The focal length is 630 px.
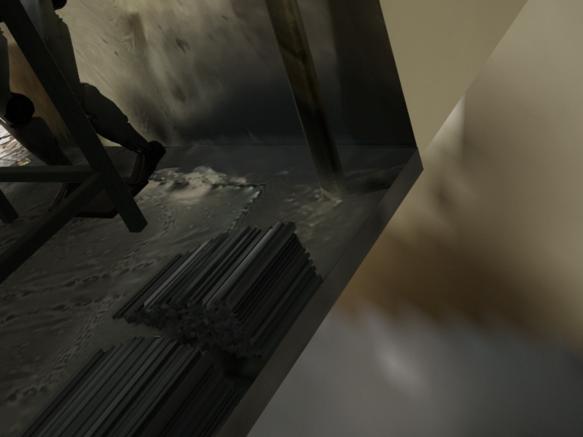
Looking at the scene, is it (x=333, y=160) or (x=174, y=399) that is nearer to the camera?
(x=174, y=399)

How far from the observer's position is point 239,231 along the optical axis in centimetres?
138.3

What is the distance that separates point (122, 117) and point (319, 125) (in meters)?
0.748

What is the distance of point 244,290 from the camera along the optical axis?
1.181 m

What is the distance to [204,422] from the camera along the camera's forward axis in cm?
112.8

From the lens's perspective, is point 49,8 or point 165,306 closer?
point 165,306

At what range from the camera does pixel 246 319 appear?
1.198 metres

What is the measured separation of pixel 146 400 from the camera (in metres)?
1.069

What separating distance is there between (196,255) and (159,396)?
19.41 inches

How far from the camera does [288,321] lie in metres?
1.300

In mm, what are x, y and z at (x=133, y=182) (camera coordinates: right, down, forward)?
(-515, -117, 2058)

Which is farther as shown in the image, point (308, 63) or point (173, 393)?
point (308, 63)

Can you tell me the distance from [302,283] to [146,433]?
1.492ft

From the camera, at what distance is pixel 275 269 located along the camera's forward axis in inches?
49.38

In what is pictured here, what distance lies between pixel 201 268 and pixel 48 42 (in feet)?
2.740

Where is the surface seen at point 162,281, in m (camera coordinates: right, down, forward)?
(-0.317, 0.153, 1.548)

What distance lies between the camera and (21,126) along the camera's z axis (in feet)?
6.498
